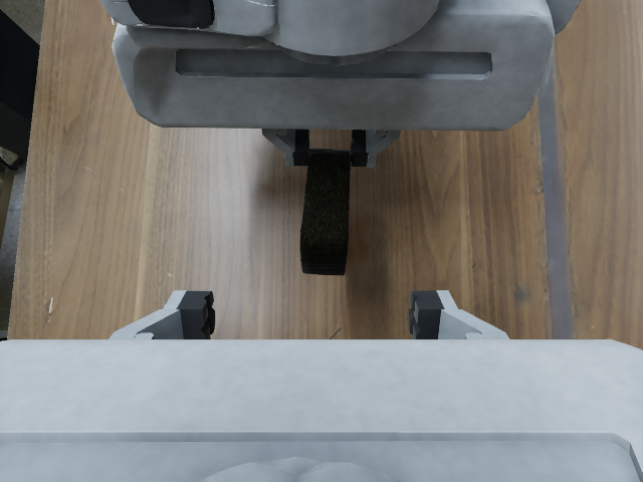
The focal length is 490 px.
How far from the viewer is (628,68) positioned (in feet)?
1.465

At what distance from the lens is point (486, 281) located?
42.0 centimetres

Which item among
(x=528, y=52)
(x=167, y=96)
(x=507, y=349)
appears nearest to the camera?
(x=507, y=349)

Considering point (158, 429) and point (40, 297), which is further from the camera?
point (40, 297)

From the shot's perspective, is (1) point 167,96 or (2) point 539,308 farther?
(2) point 539,308

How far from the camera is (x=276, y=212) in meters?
0.430

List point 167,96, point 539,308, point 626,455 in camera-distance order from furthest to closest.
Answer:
point 539,308
point 167,96
point 626,455

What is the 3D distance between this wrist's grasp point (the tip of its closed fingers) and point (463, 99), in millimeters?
125

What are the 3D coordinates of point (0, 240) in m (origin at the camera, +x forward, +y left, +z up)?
(1.300, 0.859, 0.001)

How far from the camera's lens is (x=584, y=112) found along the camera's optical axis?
1.447 ft

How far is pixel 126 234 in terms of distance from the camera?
0.427 metres

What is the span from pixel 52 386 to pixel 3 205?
1.416 m

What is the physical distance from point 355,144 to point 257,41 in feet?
0.345

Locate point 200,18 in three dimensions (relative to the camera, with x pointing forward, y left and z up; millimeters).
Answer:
(177, 44, 81)

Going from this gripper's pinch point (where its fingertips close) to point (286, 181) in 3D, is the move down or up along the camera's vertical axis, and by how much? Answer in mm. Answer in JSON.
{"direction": "up", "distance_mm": 79}

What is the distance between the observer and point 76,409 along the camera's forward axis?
0.116 m

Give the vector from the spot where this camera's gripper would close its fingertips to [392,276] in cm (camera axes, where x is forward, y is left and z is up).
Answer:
(22.5, -6.5, -0.5)

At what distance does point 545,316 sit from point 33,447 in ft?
1.314

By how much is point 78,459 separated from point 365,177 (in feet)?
1.168

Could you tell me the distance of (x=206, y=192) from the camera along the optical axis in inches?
17.02

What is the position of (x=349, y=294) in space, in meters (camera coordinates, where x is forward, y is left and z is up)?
(0.419, -0.024, -0.046)

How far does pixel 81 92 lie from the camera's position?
0.445m

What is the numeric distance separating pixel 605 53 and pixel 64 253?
521 millimetres

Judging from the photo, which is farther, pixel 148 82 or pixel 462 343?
pixel 148 82

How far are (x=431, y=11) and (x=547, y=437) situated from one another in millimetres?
152

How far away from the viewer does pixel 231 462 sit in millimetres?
105

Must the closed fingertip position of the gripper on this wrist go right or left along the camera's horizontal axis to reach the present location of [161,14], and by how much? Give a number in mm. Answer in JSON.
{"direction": "left", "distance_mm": 55}
